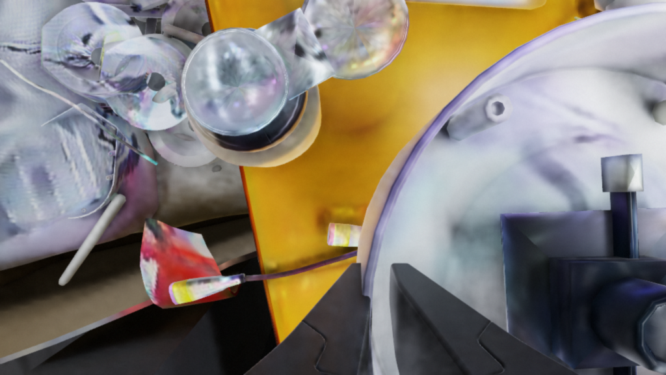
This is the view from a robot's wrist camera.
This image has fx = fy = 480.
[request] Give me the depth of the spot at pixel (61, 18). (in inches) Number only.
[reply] 23.7
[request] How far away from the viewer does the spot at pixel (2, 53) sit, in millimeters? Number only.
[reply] 576
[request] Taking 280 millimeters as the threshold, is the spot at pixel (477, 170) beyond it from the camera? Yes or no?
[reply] no
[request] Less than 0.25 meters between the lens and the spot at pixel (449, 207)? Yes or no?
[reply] yes
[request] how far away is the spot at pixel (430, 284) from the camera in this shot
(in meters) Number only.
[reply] 0.096
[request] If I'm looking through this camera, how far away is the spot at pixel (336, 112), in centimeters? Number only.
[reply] 32.0
